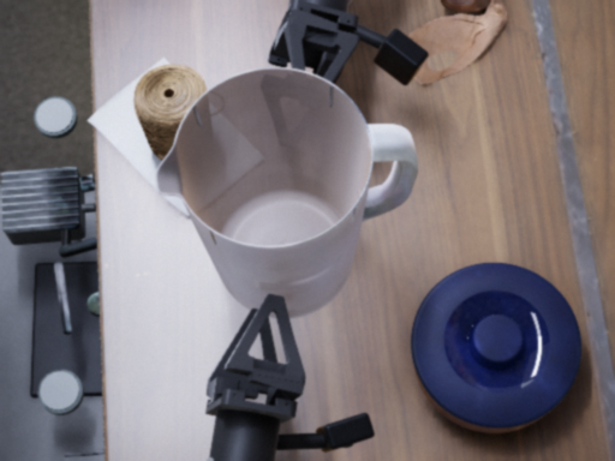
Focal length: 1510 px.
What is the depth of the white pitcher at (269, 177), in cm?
131.2
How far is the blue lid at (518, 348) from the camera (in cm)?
138.6
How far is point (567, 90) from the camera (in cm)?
153.6
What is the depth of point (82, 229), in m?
2.062
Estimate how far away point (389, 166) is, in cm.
151.4
